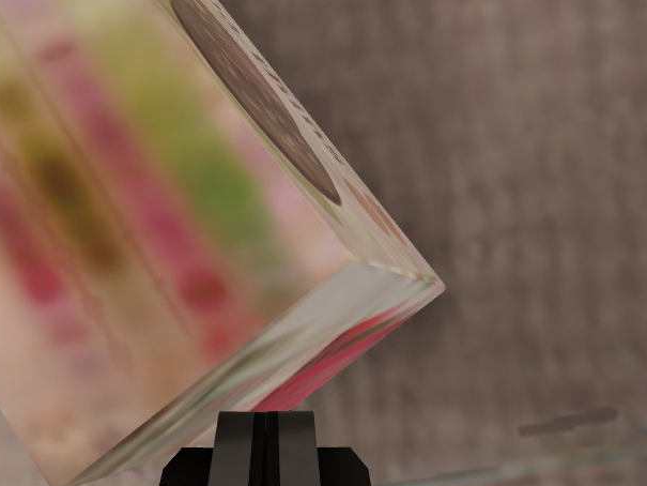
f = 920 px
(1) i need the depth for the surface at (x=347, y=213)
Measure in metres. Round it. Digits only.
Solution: 0.14
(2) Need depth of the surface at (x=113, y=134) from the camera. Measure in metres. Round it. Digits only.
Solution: 0.12
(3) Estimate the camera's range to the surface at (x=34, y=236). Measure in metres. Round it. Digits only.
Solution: 0.12
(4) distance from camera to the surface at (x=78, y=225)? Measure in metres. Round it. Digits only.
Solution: 0.12
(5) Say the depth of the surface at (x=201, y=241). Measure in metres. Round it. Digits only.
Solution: 0.12
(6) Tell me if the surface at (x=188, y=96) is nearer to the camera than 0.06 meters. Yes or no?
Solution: no
